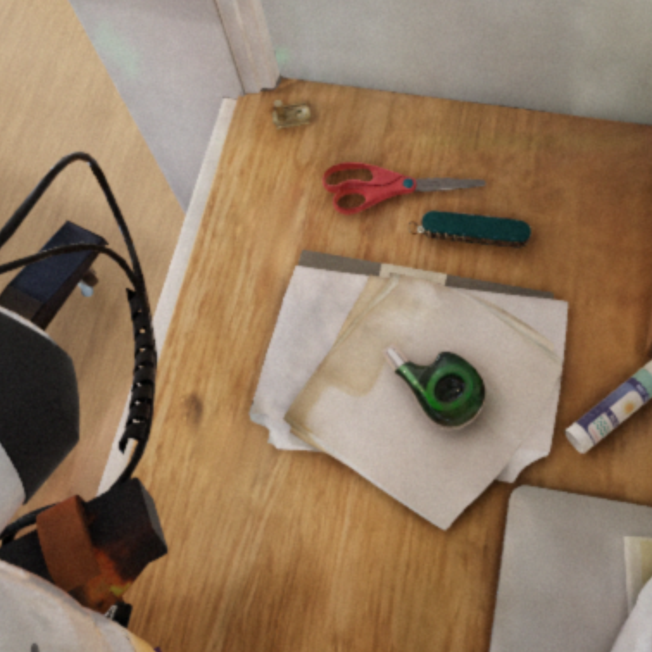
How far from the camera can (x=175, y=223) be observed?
1.609m

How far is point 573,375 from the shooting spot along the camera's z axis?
691 millimetres

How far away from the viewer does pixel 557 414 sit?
683 mm

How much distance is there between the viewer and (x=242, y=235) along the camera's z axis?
0.766 m

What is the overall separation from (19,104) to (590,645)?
1489 millimetres

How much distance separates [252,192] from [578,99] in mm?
293

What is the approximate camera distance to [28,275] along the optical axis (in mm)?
1445

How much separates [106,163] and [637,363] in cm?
121.4

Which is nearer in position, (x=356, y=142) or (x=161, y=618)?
(x=161, y=618)

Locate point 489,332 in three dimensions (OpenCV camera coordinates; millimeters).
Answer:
(128, 4, 701)

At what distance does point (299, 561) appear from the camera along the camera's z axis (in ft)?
2.203

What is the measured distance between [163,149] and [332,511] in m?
0.455

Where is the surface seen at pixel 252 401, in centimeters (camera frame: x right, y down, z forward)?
(-5.4, 5.6, 71.6)

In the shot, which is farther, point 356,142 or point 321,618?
point 356,142

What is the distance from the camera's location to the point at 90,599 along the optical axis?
1.514 ft

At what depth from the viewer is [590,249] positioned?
0.724 meters

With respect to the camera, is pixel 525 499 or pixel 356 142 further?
pixel 356 142
